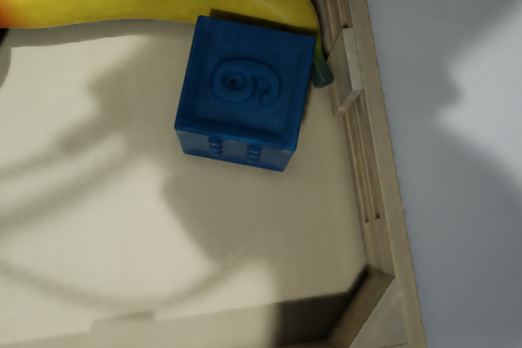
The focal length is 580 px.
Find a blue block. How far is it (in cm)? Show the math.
Pixel: (240, 89)
Opposite edges: (183, 82), (304, 105)
Size in the image = √((304 − 183)² + (105 − 82)²) = 123 px
Physical size ≈ 5.4 cm
Depth = focal length × physical size ÷ size in the image = 580 × 5.4 ÷ 123 = 25.5 cm
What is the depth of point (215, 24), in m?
0.260
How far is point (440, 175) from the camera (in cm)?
31.8
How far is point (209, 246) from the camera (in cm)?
30.0
